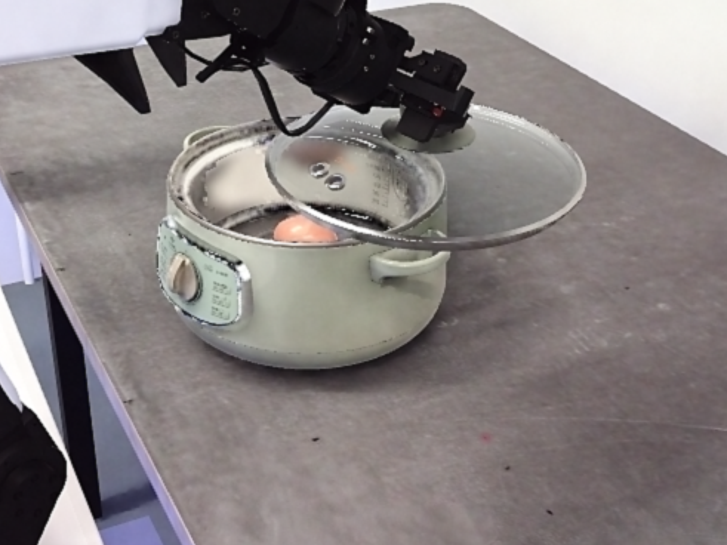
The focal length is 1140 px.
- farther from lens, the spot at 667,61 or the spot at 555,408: The spot at 667,61
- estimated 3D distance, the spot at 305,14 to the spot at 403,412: 36.8 cm
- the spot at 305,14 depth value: 66.9 cm
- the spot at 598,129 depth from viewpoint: 138.9 cm
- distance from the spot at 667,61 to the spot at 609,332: 50.7 cm
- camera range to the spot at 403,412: 91.7 cm
